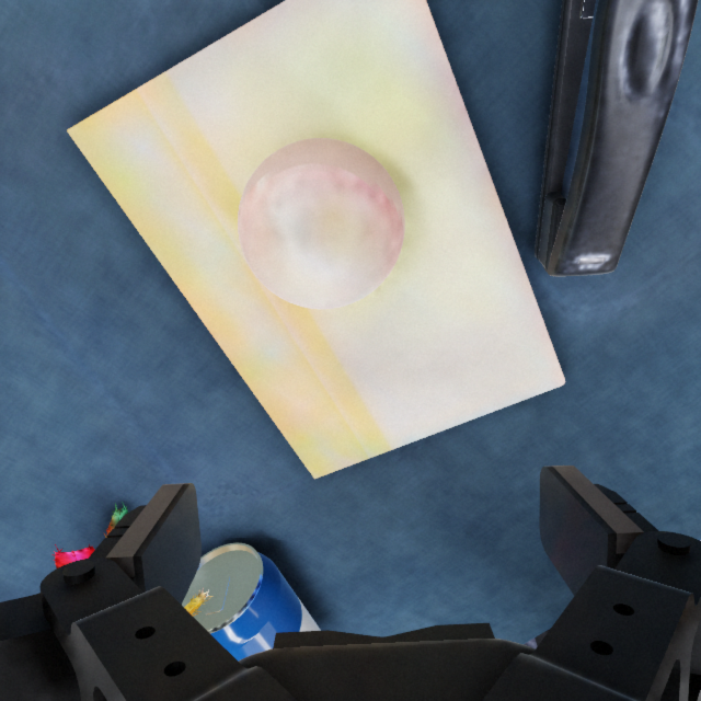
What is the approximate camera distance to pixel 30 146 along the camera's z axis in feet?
0.785

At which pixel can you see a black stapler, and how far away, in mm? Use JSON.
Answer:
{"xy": [633, 95], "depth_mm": 189}

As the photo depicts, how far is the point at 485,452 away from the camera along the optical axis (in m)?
0.328

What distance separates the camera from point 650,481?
0.341 meters

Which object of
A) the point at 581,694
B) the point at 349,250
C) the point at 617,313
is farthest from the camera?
the point at 617,313

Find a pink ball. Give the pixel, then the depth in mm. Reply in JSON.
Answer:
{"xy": [334, 191], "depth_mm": 190}

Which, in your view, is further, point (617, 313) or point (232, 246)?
point (617, 313)

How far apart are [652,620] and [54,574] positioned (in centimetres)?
9.2

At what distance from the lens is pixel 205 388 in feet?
0.993

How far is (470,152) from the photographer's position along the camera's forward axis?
23.7cm

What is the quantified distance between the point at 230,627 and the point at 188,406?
121 millimetres

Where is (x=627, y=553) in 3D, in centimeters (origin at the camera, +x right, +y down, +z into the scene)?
(4.6, 3.4, 9.6)

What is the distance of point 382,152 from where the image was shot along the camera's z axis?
23.6 centimetres

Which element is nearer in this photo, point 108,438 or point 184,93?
point 184,93

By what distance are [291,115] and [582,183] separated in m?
0.114

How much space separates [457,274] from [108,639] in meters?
0.219

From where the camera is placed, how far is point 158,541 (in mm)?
114

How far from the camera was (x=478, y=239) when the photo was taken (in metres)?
0.256

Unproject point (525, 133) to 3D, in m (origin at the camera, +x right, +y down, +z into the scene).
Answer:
(0.073, -0.090, 0.239)
